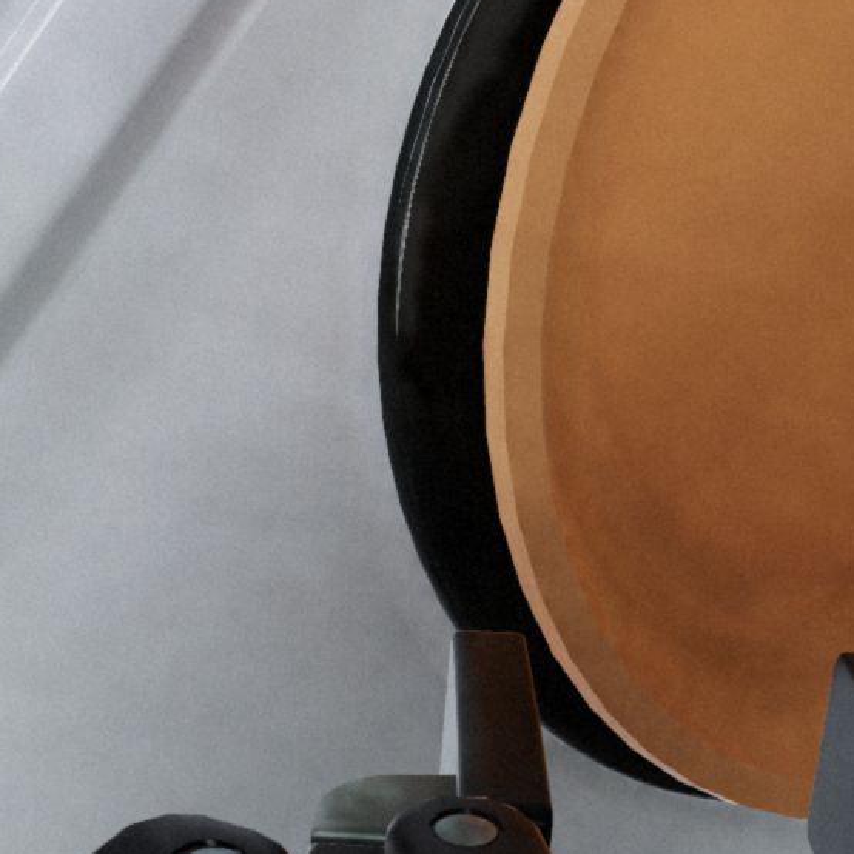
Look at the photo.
left/right + up/down from the gripper axis to the point at (0,142)
In mm, please.
Needs 77 millimeters to the left and 49 millimeters up to point at the point at (0,142).
In camera terms, does the TCP go up or down to point at the point at (674,50)?
Camera frame says up.
I need to know whether the point at (236,122) is less than 200 millimeters from the hand's fingertips. Yes or no?
yes
Determine the left-right offset of the point at (674,50) from the fingertips. In mm, please.
Estimate: 12 millimeters to the right.
